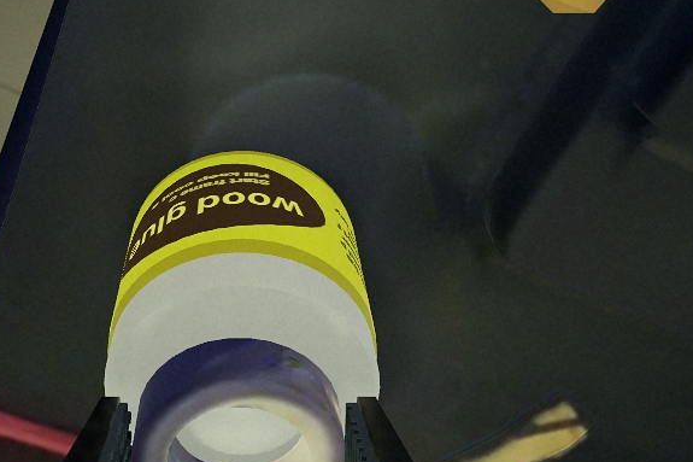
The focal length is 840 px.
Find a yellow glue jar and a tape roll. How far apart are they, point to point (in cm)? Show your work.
Yellow glue jar: pixel (199, 216), depth ≈ 23.8 cm
Tape roll: pixel (289, 395), depth ≈ 20.0 cm
Difference in the image plane ≈ 5.0 cm
Depth difference = 23.8 - 20.0 = 3.8 cm
Straight-line distance = √(difference in the image plane² + depth difference²) = √(5.0² + 3.8²) = 6.3 cm
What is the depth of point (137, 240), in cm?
25.5
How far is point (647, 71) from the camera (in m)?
0.249
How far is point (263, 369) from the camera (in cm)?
20.1
